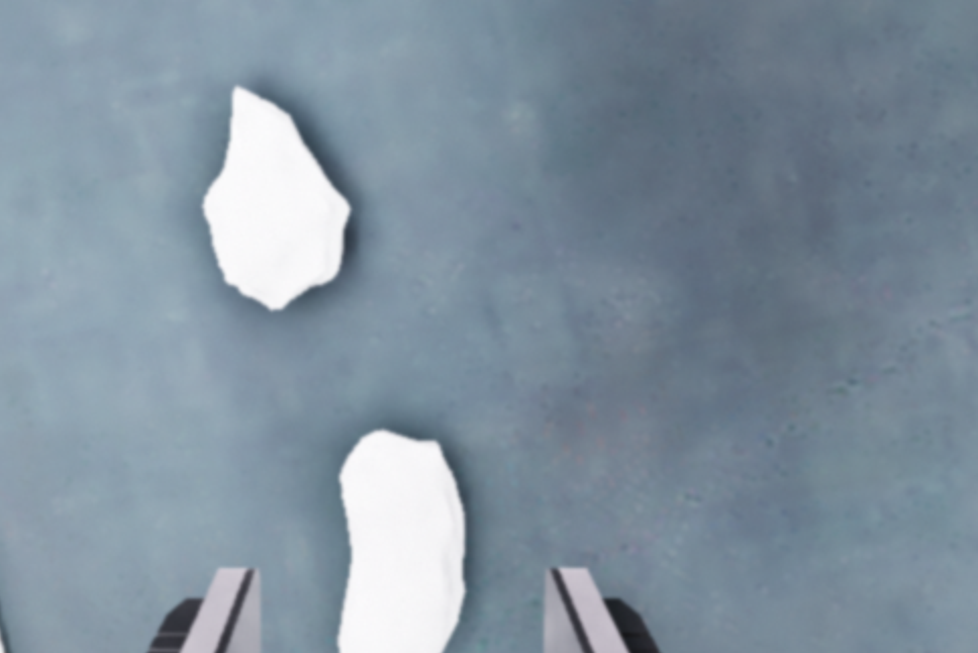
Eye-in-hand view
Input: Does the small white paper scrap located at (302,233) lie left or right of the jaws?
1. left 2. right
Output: 1.
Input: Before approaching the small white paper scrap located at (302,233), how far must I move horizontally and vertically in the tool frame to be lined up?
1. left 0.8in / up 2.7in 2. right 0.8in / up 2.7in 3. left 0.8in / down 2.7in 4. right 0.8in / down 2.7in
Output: 1.
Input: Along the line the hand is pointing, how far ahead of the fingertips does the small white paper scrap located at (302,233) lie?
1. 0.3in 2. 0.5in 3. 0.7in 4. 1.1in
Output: 4.
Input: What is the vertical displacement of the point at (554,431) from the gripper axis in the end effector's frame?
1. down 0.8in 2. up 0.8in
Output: 2.
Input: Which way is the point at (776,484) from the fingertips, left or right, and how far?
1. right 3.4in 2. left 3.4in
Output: 1.
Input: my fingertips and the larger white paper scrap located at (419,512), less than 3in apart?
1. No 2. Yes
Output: 2.
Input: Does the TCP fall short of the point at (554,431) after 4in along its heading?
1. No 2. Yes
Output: 1.
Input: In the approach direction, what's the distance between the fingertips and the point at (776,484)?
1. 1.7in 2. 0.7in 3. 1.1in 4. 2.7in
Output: 1.
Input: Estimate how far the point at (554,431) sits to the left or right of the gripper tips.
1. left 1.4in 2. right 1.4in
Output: 2.
